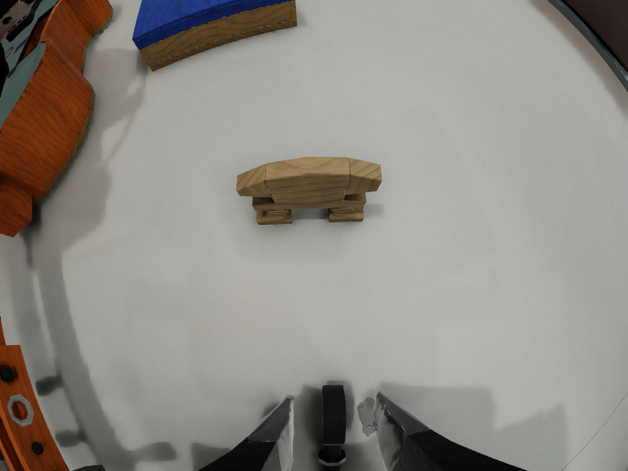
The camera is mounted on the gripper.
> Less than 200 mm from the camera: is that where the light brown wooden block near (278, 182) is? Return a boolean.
True
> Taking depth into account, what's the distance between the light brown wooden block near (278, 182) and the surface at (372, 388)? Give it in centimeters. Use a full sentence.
The segment joining the light brown wooden block near (278, 182) and the surface at (372, 388) has a length of 9.1 cm.
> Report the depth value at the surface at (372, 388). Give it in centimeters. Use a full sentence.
The surface at (372, 388) appears at a camera distance of 10.8 cm.
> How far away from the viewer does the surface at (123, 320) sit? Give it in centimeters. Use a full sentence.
From where the picture was taken, the surface at (123, 320) is about 11.5 cm away.
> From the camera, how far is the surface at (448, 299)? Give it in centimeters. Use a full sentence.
From where the picture was taken, the surface at (448, 299) is about 11.6 cm away.
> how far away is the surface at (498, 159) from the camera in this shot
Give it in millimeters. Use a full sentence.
The camera is separated from the surface at (498, 159) by 133 mm.
